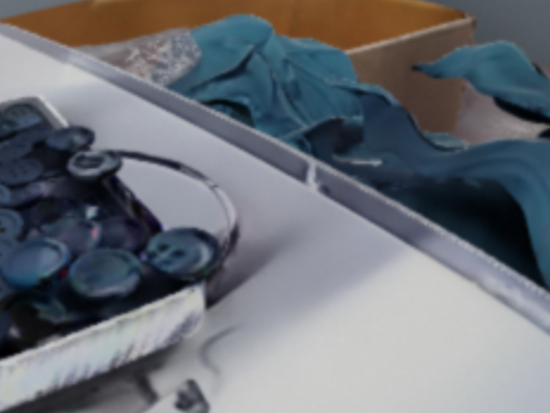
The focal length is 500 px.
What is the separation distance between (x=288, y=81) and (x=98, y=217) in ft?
1.144

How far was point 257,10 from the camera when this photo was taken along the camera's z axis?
1.150 m

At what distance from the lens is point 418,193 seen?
0.285m

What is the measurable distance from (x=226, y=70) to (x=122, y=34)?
2.006ft

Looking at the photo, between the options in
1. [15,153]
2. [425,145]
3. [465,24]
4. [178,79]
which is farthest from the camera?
[465,24]

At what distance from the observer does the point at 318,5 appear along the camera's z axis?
116.9 centimetres

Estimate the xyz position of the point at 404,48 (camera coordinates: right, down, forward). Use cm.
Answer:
(18.1, -20.7, 63.7)

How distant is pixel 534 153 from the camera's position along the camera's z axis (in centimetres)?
22.8

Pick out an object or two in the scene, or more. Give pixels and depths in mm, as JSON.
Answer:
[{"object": "shirt button", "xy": [22, 264], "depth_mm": 85}]

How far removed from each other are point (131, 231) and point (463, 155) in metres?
0.196

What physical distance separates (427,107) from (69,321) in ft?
2.525

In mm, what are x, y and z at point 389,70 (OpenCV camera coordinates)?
(154, -173, 623)

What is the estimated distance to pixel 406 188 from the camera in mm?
293

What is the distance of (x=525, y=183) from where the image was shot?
0.210 m

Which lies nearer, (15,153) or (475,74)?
(15,153)

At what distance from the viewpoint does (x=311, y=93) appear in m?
0.452

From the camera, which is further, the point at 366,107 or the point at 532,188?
the point at 366,107

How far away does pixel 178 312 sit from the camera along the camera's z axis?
87 mm
